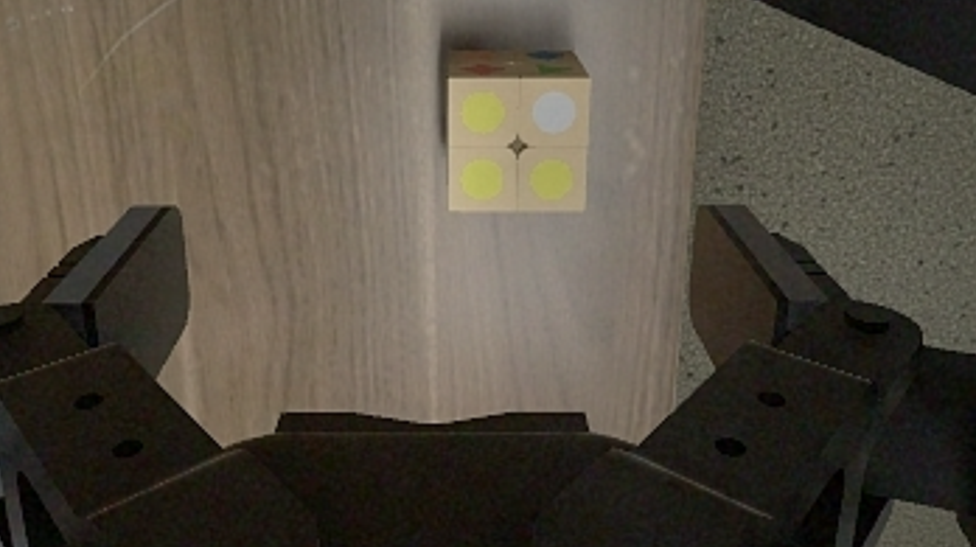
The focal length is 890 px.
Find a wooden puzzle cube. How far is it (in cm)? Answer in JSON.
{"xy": [511, 133], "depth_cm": 30.9}
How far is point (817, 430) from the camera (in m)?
0.076
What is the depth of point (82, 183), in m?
0.368
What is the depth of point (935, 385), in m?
0.100
